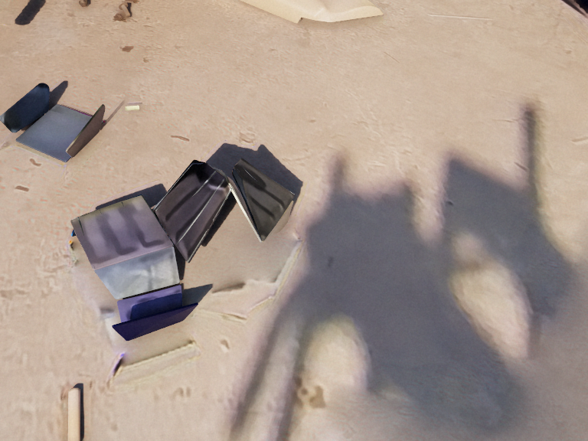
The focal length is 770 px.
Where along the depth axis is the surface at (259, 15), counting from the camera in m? 0.977 meters
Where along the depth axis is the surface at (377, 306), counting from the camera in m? 0.680 meters
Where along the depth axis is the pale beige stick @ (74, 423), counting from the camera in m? 0.584 meters
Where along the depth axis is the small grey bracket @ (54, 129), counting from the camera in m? 0.807 meters
